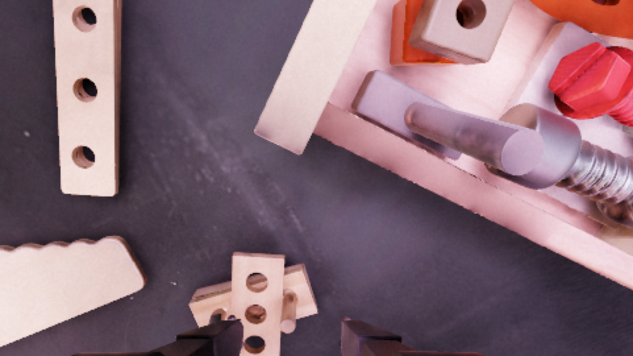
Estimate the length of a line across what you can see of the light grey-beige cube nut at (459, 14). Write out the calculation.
Real span: about 3.4 cm
Edge pixels: (422, 0), (502, 30)
Span in pixels = sqrt((502 - 422)^2 + (30 - 0)^2) = 85 px
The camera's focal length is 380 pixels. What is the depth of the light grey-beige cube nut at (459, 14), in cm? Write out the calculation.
Distance = focal length * real span / span in pixels = 380 * 3.4 / 85 = 15.2 cm
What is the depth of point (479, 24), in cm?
14.1
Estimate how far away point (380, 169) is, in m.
0.22
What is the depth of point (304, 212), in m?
0.22
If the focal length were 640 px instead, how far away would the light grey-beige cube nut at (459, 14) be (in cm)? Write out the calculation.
Distance = focal length * real span / span in pixels = 640 * 3.4 / 85 = 25.6 cm
